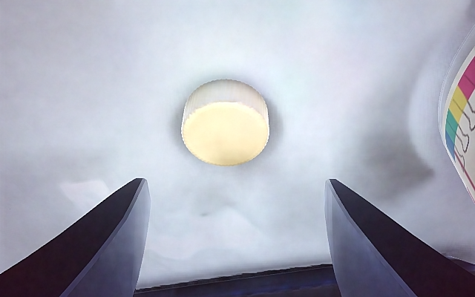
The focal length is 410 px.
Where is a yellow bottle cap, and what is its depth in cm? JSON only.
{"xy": [210, 122], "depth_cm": 13.7}
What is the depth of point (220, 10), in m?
0.125
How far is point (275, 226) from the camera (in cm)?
19.5
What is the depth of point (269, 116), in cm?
15.1
